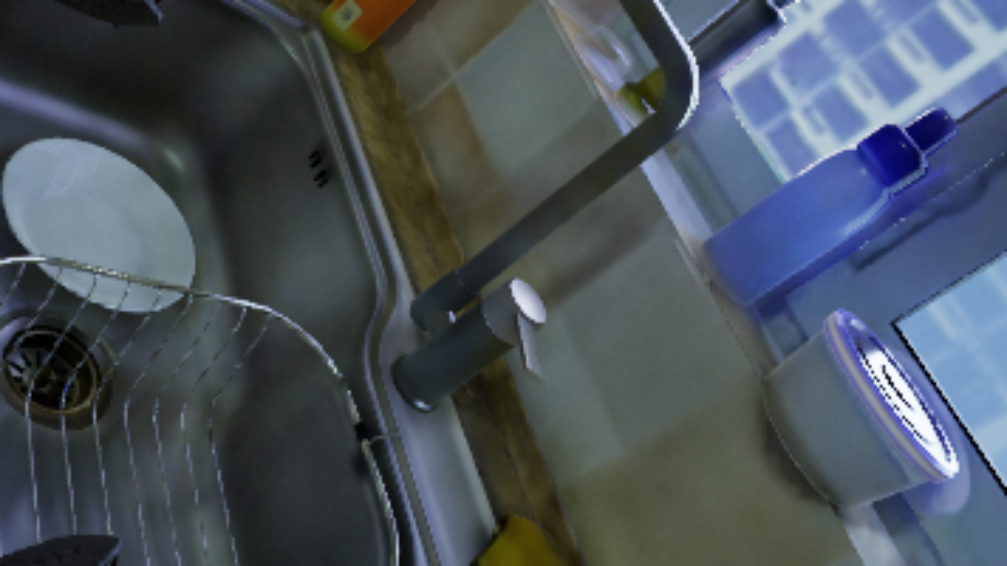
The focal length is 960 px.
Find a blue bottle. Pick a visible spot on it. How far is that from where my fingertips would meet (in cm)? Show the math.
Where the fingertips would meet: pixel (165, 275), depth ~ 19.6 cm
Blue bottle: pixel (790, 210), depth ~ 78.1 cm
Forward = object depth - fingertip depth = 78.1 - 19.6 = 58.5 cm
Right of the fingertips ~ 29.9 cm
Down from the fingertips ~ 0.5 cm
Total distance = sqrt(forward**2 + right**2 + down**2) = sqrt(58.5**2 + 29.9**2 + 0.5**2) = 65.7 cm
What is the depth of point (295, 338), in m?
0.879
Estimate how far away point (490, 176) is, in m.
0.974
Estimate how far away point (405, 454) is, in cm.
72.1
